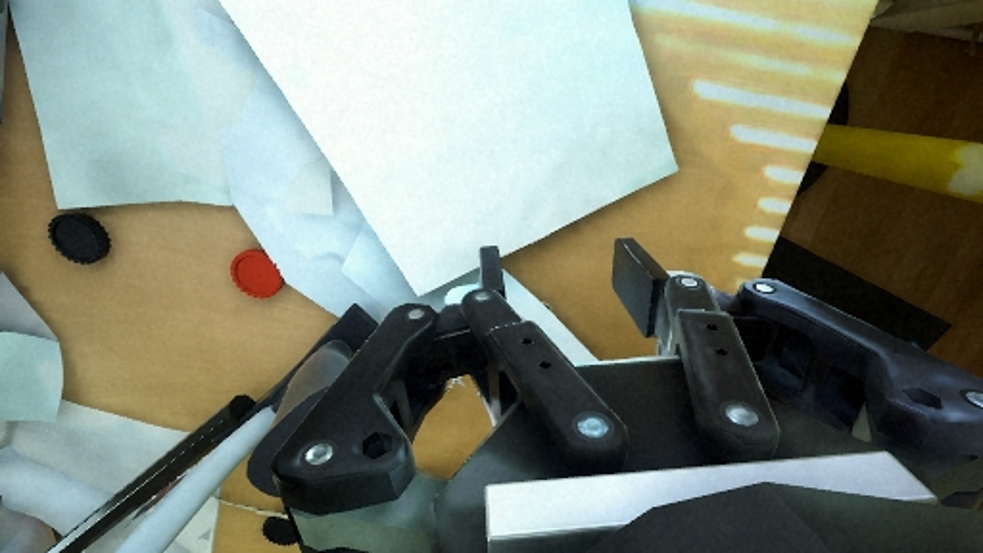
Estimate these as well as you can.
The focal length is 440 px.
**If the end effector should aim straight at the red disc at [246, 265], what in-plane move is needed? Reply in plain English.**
Before approaching the red disc at [246, 265], the arm must first move 17.0 cm left and 4.5 cm down.

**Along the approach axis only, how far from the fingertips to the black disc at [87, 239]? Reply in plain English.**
The fingertips would come level with the black disc at [87, 239] after a forward move of 10.9 cm.

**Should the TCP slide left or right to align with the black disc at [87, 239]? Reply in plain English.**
The side of the gripper that the black disc at [87, 239] is on is the left.

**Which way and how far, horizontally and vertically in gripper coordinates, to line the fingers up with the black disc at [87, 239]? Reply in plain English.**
The sideways and vertical offset from the gripper's axis to the black disc at [87, 239] is 26.4 cm left and 2.8 cm down.

